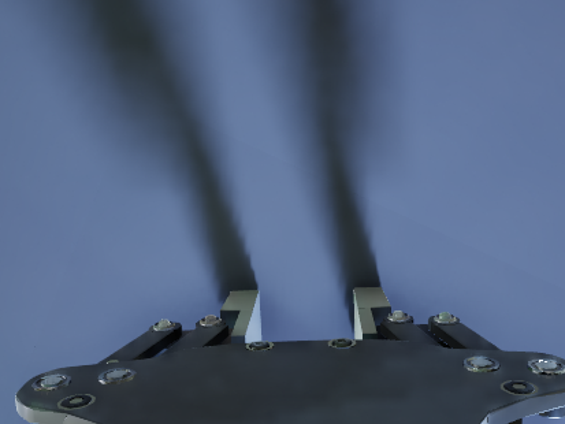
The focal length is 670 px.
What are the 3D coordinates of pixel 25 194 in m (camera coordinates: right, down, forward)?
(-0.066, -0.004, 0.176)

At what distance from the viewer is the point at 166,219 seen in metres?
0.175

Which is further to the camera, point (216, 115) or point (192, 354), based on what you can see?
point (216, 115)

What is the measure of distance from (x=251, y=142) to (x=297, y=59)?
24 mm

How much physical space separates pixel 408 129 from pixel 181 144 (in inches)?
2.27

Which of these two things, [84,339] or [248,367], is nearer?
[248,367]

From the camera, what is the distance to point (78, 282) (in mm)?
178

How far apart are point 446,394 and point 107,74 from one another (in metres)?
0.117

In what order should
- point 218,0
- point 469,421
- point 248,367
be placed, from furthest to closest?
point 218,0 → point 248,367 → point 469,421

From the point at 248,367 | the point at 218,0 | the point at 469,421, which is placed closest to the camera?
the point at 469,421

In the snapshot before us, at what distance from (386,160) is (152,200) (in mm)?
61

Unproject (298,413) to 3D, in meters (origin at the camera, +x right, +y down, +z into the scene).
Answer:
(0.002, 0.029, 0.094)

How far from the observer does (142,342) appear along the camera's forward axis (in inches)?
5.50

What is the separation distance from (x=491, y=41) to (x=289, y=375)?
0.336ft

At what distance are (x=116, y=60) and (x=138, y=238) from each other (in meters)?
0.045

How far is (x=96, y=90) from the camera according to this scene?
17.1 centimetres

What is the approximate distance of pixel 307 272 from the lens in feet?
0.575

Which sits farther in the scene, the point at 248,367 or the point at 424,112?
the point at 424,112

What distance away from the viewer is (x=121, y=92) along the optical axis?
171mm

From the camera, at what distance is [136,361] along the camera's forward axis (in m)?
0.117

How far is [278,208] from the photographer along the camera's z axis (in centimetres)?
17.3

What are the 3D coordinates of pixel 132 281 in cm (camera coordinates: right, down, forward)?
(-4.0, 1.8, 17.8)

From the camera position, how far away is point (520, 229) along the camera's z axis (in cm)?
17.1
